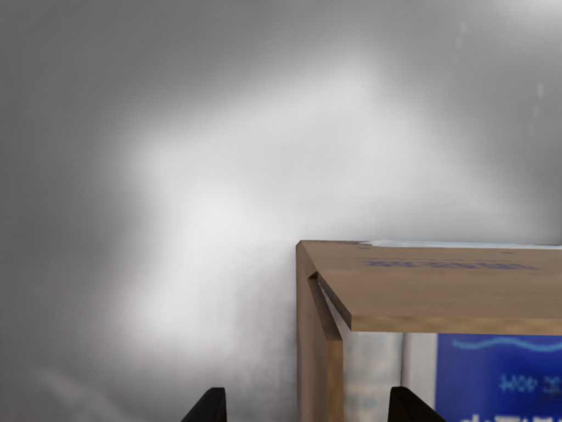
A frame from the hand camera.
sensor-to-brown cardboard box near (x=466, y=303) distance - 0.074 meters.
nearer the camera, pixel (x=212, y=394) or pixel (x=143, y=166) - Pixel (x=212, y=394).
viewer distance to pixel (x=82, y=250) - 0.212 meters.
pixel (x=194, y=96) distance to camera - 0.212 meters.
